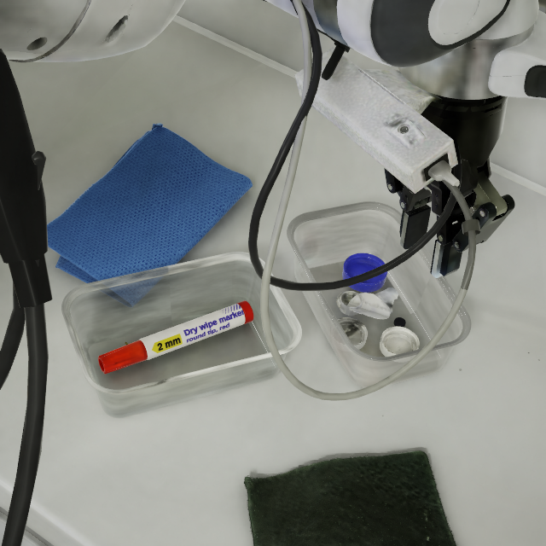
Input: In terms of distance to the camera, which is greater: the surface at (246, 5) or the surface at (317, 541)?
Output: Looks like the surface at (246, 5).
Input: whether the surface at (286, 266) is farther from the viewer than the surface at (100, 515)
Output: yes
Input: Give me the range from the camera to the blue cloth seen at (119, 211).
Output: Looks like 96.0 centimetres.
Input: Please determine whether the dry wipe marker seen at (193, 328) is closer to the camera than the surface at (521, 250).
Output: yes
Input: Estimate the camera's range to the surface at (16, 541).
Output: It's roughly 35.4 centimetres from the lens.
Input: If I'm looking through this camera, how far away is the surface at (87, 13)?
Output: 41.3 centimetres or so.
